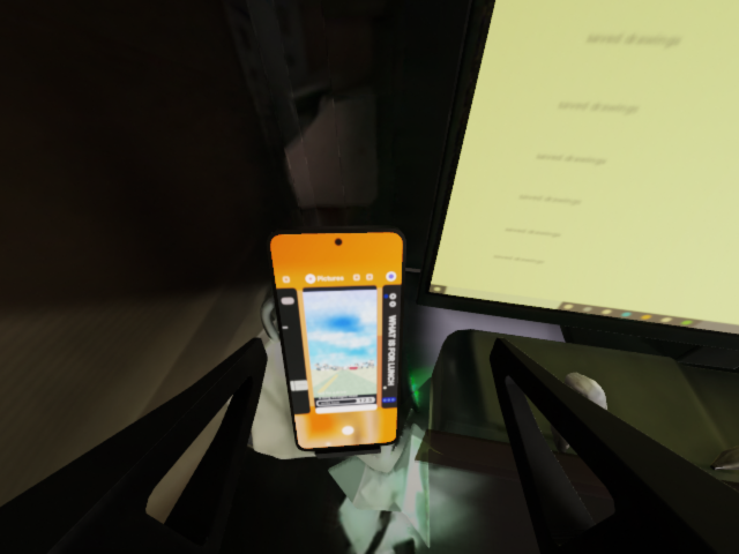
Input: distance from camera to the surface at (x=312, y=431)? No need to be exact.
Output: ~0.21 meters
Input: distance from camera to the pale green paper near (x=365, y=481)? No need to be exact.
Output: ~0.20 meters
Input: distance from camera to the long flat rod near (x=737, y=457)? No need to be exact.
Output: ~0.13 meters
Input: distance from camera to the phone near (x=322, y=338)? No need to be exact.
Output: ~0.18 meters
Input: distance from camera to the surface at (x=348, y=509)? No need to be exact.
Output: ~0.20 meters
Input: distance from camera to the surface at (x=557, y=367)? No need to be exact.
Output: ~0.17 meters
